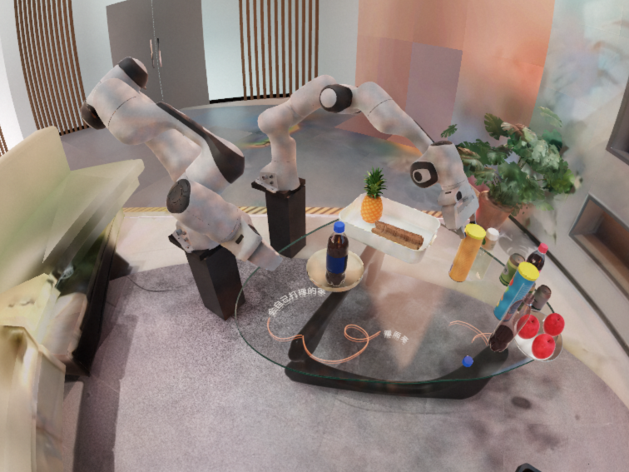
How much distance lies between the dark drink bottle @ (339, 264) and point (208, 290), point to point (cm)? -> 61.0 cm
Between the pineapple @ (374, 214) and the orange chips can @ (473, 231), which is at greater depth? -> the pineapple
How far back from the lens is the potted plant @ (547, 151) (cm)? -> 115.8 cm
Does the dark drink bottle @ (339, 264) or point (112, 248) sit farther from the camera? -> point (112, 248)
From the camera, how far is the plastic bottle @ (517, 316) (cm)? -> 63.1 cm
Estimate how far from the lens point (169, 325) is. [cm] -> 122.4 cm
